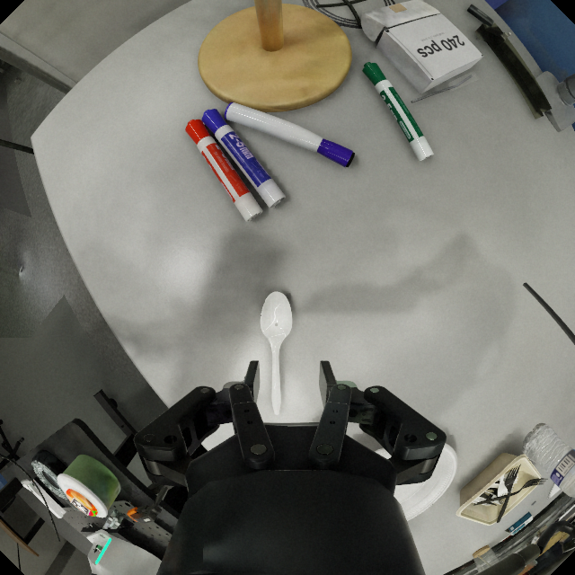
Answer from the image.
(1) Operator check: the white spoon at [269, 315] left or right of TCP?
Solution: left
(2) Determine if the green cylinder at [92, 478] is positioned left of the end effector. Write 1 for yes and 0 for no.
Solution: 1
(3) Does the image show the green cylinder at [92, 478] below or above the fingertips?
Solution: below
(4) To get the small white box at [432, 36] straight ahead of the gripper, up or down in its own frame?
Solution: up
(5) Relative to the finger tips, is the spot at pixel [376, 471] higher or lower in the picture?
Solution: lower
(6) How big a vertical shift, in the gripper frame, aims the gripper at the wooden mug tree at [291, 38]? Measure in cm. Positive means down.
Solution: -32.0
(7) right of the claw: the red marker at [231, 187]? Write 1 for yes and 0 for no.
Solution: 0
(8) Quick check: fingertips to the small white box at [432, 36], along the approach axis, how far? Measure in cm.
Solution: 3.4
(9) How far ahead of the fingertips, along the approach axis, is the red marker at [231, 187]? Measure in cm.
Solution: 5.4
